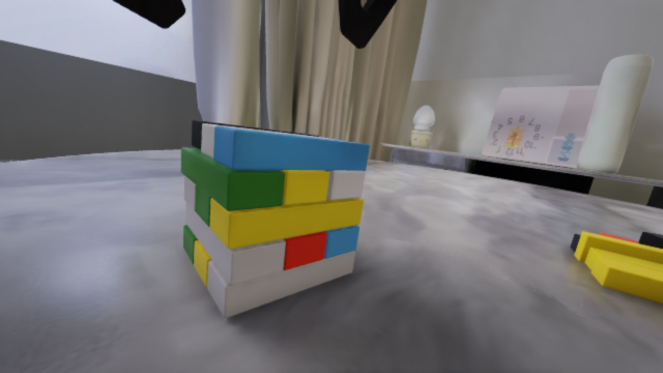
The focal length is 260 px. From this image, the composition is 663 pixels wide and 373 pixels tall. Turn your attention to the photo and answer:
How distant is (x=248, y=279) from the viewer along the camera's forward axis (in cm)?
7.3

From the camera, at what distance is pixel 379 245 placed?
13.8 cm

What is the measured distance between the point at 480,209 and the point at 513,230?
0.060 metres

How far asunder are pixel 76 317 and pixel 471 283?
0.133 m

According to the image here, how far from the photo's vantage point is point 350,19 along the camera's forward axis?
11.4 centimetres

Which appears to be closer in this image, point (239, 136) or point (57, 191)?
point (239, 136)

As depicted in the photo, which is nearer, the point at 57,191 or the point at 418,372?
the point at 418,372

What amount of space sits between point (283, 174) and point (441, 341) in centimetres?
6.6

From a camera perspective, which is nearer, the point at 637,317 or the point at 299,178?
the point at 299,178

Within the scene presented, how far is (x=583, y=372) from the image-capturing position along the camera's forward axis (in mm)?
70

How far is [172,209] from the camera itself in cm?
14.9

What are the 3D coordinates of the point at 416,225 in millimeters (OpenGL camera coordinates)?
(59, -27, -180)

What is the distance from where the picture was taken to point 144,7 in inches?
4.62

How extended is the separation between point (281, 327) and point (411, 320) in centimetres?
4.1

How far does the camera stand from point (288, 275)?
8.3cm

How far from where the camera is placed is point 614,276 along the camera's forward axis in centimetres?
12.1

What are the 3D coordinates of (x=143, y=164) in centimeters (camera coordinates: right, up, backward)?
(-19.0, 2.2, -26.2)
